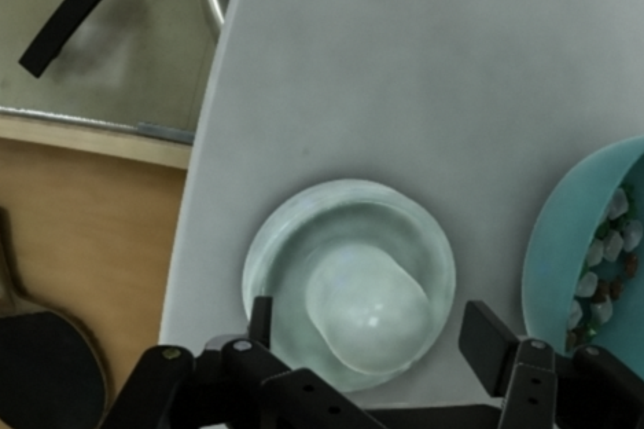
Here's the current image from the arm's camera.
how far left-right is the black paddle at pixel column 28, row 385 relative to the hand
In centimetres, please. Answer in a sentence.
Compared with the fingertips, the black paddle at pixel column 28, row 385 sits off to the side by 29 centimetres left.

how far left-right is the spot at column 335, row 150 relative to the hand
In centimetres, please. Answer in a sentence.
Compared with the fingertips, the spot at column 335, row 150 sits off to the side by 1 centimetre left.

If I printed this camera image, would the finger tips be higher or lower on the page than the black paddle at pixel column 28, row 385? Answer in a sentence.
The finger tips are higher in the camera image.

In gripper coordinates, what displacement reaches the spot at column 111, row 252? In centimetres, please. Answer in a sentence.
The hand-frame displacement from the fingertips to the spot at column 111, row 252 is 18 centimetres left, 3 centimetres down and 18 centimetres forward.

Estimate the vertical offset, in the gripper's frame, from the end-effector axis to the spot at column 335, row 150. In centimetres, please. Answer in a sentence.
The gripper's vertical error to the spot at column 335, row 150, expressed in its own frame, is 6 centimetres up.

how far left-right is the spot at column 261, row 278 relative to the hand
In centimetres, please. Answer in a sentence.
Compared with the fingertips, the spot at column 261, row 278 sits off to the side by 4 centimetres left.

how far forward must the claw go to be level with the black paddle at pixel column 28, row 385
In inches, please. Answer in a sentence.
The remaining forward travel before the fingers are even with the black paddle at pixel column 28, row 385 is 6 inches.

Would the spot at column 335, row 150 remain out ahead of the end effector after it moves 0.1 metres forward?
No

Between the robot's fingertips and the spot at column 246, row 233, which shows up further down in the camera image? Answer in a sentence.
The robot's fingertips are further down in the camera image.

